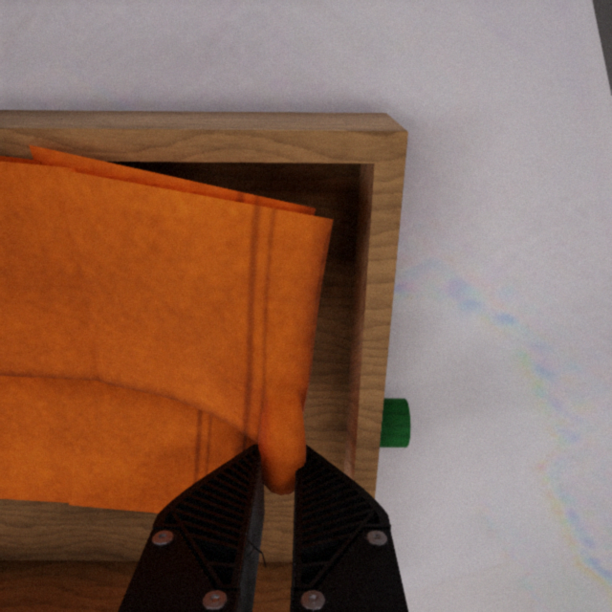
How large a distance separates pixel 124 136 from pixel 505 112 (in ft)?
0.379

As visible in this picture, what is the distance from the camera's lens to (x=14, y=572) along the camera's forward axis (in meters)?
0.248

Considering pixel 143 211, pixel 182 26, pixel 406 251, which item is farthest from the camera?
pixel 406 251

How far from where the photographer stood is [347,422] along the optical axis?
21.1 cm

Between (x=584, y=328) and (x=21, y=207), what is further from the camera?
(x=584, y=328)

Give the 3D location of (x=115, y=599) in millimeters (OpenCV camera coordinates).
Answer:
(-86, 133, 236)

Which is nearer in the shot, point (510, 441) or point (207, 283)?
point (207, 283)

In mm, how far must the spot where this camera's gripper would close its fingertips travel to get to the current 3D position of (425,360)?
75

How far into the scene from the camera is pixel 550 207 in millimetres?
179

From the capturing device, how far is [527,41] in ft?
0.512

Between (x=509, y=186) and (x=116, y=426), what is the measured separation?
0.559 ft

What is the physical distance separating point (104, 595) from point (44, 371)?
0.125 metres

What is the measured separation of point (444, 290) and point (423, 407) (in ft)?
0.177

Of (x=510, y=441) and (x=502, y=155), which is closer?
(x=502, y=155)

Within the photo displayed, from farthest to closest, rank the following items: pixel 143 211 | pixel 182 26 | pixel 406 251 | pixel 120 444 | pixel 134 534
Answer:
pixel 134 534, pixel 120 444, pixel 406 251, pixel 182 26, pixel 143 211

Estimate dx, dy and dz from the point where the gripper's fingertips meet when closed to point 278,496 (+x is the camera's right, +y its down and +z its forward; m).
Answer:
(-0.004, 0.028, 0.062)

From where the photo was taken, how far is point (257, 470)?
155mm

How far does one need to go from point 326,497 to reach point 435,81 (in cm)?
12.8

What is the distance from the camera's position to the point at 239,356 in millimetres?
155

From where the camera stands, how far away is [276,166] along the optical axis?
6.63 inches

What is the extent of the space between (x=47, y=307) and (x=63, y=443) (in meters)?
0.077

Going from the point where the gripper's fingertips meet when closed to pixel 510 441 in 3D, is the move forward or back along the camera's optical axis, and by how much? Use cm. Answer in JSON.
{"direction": "forward", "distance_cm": 5.3}

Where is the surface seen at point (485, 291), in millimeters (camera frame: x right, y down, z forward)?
(66, -5, 193)

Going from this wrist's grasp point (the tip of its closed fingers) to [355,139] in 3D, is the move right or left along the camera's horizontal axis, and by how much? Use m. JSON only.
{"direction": "right", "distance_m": 0.021}

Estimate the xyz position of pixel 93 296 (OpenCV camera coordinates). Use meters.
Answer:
(-0.063, -0.003, 0.155)

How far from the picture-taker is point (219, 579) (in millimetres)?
113

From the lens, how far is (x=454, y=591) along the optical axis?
27.0 cm
